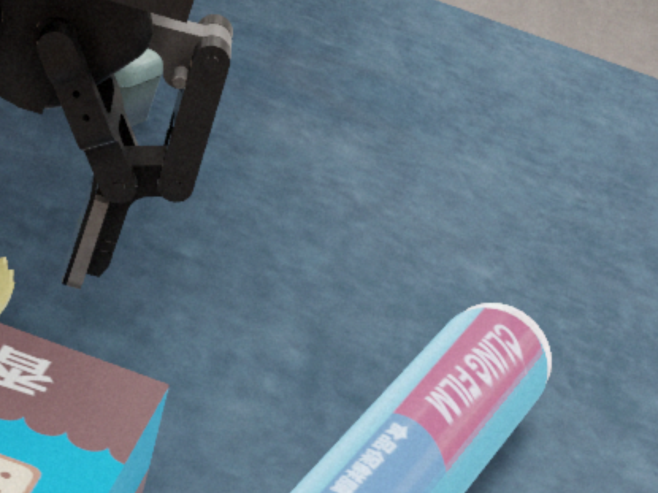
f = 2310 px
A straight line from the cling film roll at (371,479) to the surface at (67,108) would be 15.4 cm long.
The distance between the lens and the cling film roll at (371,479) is 73.8 cm.
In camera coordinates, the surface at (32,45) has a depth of 74.1 cm.
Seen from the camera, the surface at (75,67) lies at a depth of 73.6 cm.
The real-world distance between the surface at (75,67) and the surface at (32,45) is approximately 1.7 cm.
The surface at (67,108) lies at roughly 74.6 cm from the camera.
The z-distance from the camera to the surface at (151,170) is 76.9 cm.
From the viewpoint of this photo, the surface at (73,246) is 78.2 cm away.
